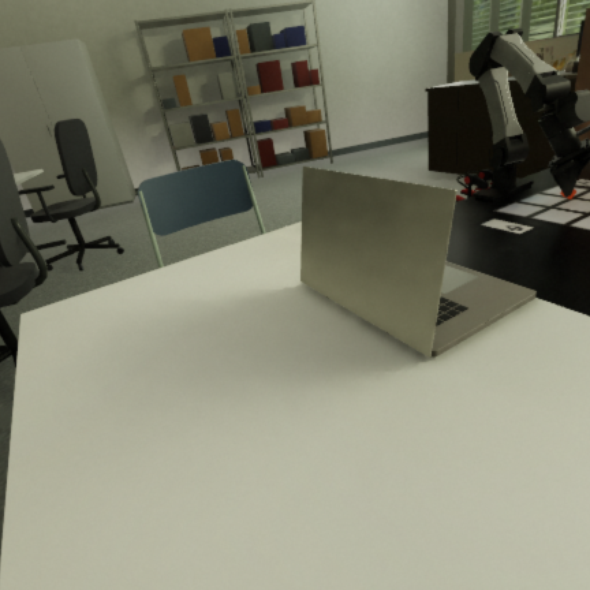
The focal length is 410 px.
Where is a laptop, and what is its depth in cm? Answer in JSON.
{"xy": [413, 291], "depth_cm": 57.7}
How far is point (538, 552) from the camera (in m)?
0.342
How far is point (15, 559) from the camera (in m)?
0.403
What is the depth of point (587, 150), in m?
0.962
